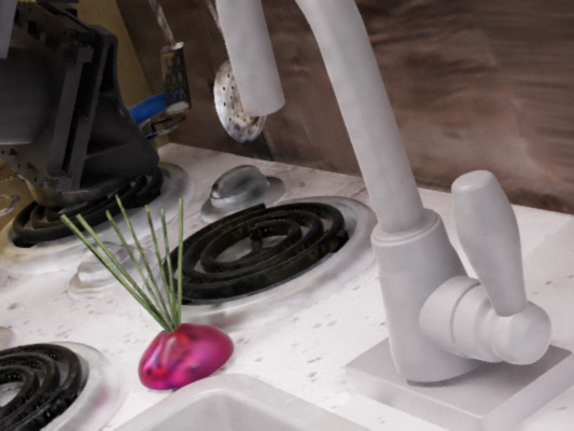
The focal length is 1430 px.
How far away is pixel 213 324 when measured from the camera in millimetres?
707

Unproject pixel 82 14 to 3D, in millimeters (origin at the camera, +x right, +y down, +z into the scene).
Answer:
(-143, -140, 992)

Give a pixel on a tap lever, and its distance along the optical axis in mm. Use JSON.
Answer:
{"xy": [475, 209], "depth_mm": 503}

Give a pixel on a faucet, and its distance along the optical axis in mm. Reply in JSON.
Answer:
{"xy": [354, 101], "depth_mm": 534}

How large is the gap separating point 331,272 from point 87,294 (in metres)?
0.169

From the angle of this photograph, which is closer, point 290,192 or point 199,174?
point 290,192

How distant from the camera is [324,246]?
0.723 metres

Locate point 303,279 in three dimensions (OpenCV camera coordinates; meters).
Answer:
(0.008, 0.032, 0.706)

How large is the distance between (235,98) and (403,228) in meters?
0.267

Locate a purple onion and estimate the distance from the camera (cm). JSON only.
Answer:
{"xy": [179, 357], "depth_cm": 66.6}

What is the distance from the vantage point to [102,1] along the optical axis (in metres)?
0.999

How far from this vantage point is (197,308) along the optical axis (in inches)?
28.18

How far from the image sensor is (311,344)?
0.664 metres

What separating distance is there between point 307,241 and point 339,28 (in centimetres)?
22.4

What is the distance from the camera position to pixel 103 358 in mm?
698

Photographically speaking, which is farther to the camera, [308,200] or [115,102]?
[115,102]

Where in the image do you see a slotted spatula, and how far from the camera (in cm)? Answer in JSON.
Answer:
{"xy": [173, 105], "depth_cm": 87.7}

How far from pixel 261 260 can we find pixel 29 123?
0.580 ft

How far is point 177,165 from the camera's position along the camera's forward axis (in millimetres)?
946

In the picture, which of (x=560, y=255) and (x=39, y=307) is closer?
(x=560, y=255)

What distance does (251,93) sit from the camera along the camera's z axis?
60.4cm
